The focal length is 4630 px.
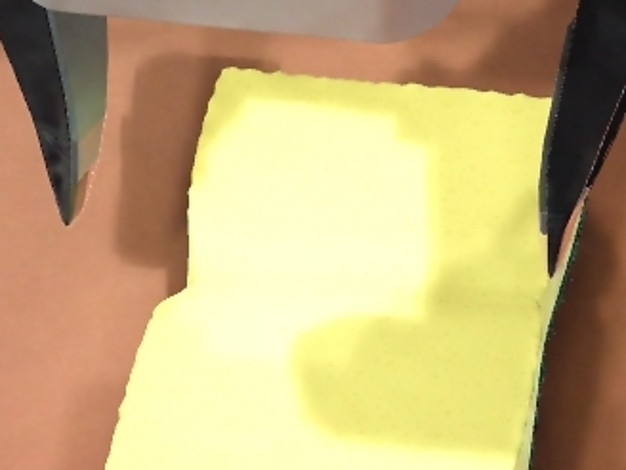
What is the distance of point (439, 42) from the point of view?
0.909m

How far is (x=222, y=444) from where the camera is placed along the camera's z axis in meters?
0.815

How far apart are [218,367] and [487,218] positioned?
5.8cm

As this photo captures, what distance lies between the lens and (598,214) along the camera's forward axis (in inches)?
34.52

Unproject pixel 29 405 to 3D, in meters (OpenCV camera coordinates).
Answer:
(-0.053, 0.032, 0.861)

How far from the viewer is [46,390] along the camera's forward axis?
0.863 meters

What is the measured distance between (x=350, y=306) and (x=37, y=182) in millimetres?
92

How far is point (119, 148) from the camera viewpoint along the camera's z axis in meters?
0.900

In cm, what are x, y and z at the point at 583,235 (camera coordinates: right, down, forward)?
(5.1, 0.0, 87.4)

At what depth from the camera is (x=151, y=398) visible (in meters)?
0.822

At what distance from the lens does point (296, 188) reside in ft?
2.790

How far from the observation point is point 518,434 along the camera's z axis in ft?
2.653

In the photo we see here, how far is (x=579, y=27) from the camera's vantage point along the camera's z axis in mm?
784

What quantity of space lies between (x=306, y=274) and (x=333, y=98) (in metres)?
0.042

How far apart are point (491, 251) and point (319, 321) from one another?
3.4cm

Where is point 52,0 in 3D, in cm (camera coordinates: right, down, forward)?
(-4.1, -3.7, 72.4)
